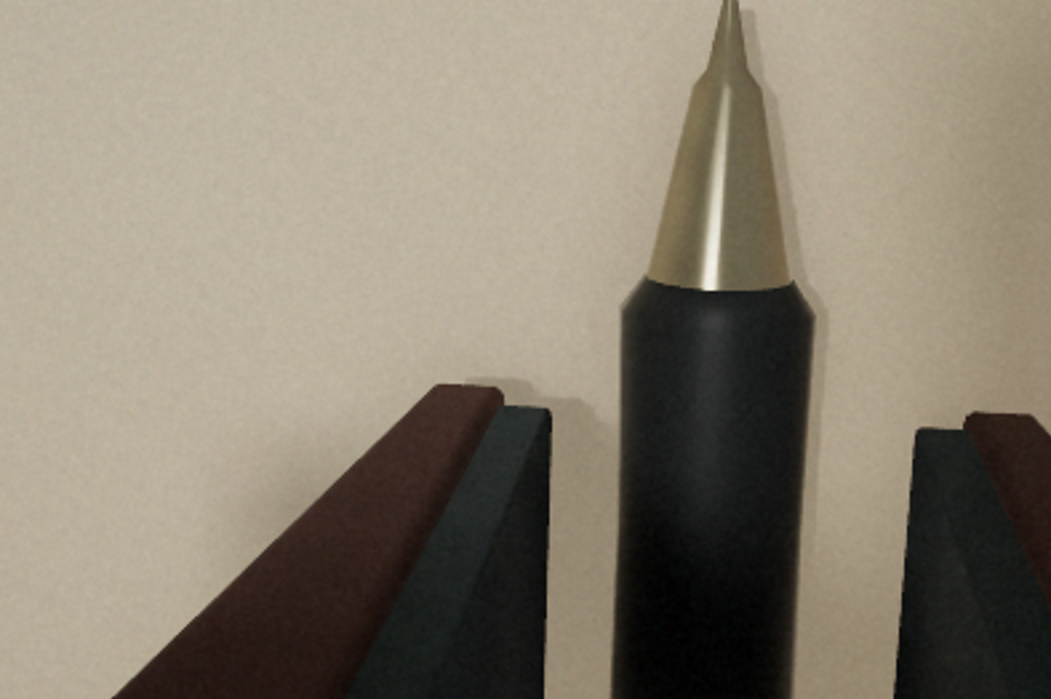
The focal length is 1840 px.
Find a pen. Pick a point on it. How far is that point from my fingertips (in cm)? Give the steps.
Where the fingertips would meet: at (724, 581), depth ≈ 10.9 cm
Pen: at (726, 468), depth ≈ 10.5 cm
Ahead = object depth - fingertip depth = 10.5 - 10.9 = -0.4 cm
Right of the fingertips ≈ 0.0 cm
Down from the fingertips ≈ -0.7 cm
Total distance = √(ahead² + right² + down²) = √((-0.4)² + 0.0² + (-0.7)²) = 0.8 cm
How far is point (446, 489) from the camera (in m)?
0.09
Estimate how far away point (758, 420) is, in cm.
10.5
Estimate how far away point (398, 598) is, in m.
0.08
